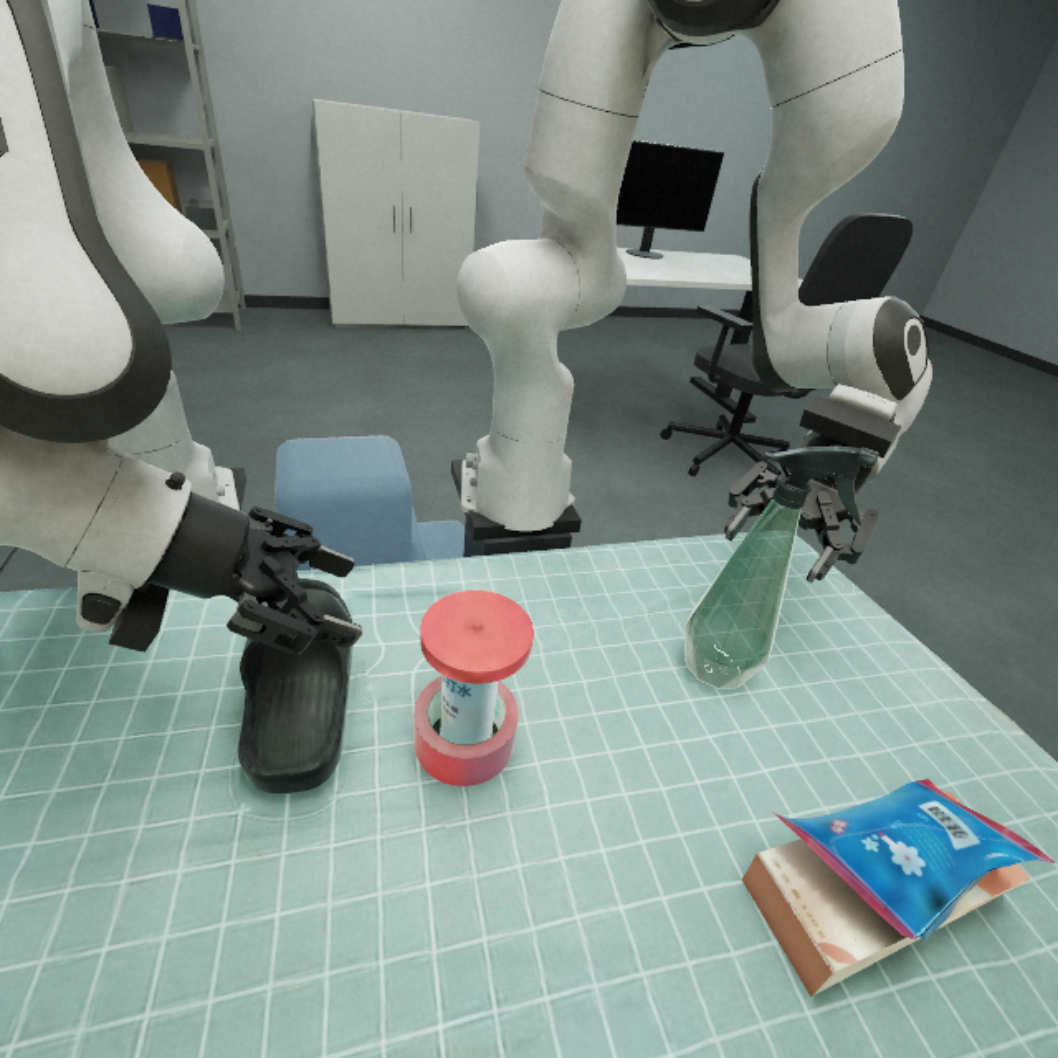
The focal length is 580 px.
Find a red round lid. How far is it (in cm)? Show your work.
Pixel: (503, 638)
Endpoints: (419, 637), (533, 637)
Size in the image = 533 − 419 = 114 px
Physical size ≈ 9.6 cm
Distance from the camera = focal length × physical size ÷ size in the image = 580 × 9.6 ÷ 114 = 48.8 cm
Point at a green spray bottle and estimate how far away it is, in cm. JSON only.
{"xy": [762, 566], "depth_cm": 58.5}
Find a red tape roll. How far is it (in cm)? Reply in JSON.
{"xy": [428, 746], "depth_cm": 52.8}
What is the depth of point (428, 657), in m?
0.471
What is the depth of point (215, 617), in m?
0.684
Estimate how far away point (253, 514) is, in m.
0.516
